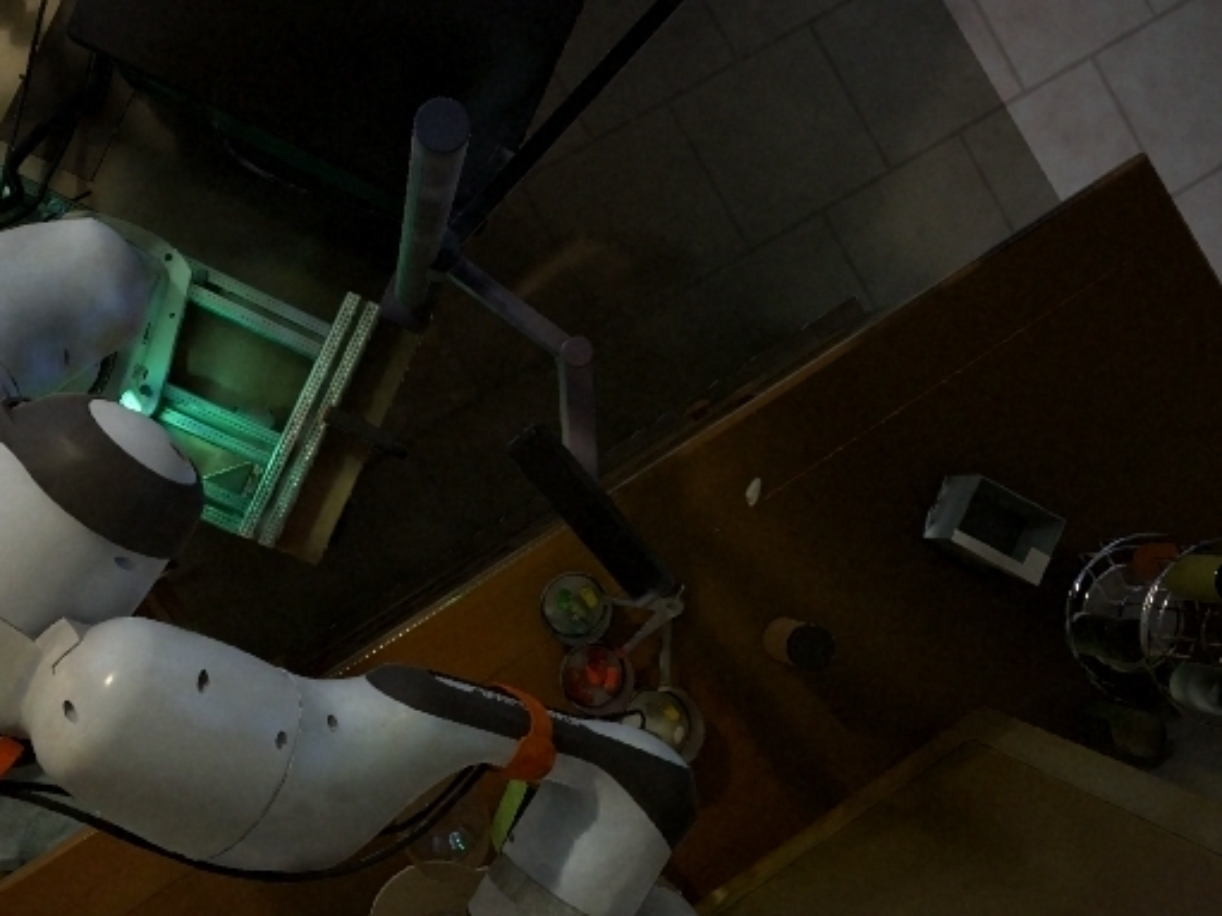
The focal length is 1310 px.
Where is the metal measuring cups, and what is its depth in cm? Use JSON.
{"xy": [553, 627], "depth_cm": 128.4}
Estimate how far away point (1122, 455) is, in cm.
137.5
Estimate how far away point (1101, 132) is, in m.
2.32
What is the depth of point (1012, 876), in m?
1.06
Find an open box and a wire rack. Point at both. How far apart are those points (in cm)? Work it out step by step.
Open box: at (1022, 546), depth ≈ 133.8 cm
Wire rack: at (1125, 587), depth ≈ 136.5 cm
Gap in the image plane ≈ 12.5 cm
Depth gap = 136.5 − 133.8 = 2.7 cm
Total distance = √(gap in the image plane² + depth gap²) = √(12.5² + 2.7²) = 12.8 cm
